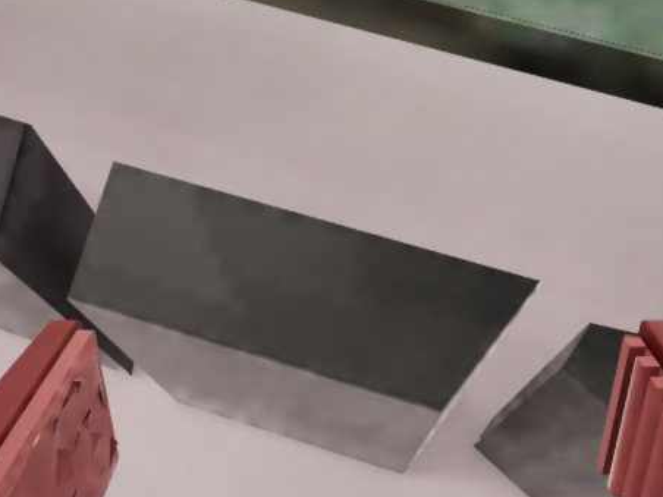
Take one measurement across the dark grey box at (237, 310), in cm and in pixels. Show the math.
Real span ≈ 33.5 cm
Opposite edges: (77, 265), (473, 378)
Span in the image = √((473 − 77)² + (378 − 265)²) = 412 px
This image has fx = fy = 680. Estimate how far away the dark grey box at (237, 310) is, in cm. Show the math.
Distance = focal length × real span / span in the image = 680 × 33.5 / 412 = 55.3 cm
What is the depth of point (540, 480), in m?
0.791
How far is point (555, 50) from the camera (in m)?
0.254
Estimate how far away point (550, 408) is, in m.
0.612
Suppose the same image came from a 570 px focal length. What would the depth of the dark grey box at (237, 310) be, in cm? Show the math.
Distance = focal length × real span / span in the image = 570 × 33.5 / 412 = 46.3 cm
